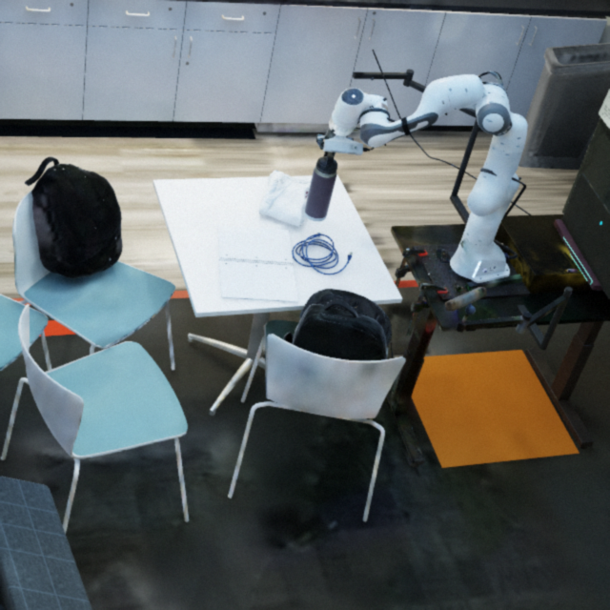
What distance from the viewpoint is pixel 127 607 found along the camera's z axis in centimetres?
358.9

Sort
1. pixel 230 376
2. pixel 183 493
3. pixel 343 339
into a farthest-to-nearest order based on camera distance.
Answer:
pixel 230 376
pixel 183 493
pixel 343 339

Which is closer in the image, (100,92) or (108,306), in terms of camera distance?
(108,306)

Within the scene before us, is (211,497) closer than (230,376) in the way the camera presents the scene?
Yes

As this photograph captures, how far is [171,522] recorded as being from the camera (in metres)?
3.87

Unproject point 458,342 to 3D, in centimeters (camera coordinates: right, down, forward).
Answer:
(69.2, 16.9, 488.4)

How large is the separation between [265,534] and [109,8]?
2630 mm

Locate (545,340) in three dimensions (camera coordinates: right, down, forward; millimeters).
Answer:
(830, 123, 3745)

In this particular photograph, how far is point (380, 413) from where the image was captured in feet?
14.65

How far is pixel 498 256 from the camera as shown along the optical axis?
3932 millimetres

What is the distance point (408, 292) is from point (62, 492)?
76.80 inches

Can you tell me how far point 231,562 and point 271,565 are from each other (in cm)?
14.1

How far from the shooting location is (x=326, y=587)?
3785mm

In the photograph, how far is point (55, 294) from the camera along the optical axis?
13.134ft

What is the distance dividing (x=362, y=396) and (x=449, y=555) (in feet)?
2.48

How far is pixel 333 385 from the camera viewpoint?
11.882 feet

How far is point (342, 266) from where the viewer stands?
3.98 meters
